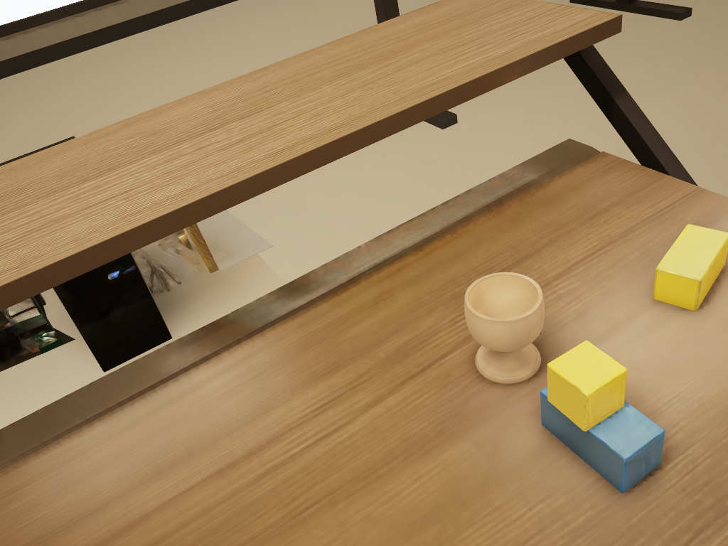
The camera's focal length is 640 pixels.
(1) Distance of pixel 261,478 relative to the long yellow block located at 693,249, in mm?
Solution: 329 mm
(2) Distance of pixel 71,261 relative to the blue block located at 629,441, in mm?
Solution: 333 mm
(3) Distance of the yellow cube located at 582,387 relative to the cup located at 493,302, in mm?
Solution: 107 mm
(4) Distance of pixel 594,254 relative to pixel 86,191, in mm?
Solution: 385 mm
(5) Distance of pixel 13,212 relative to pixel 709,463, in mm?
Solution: 467 mm
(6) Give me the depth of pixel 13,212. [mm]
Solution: 450 mm
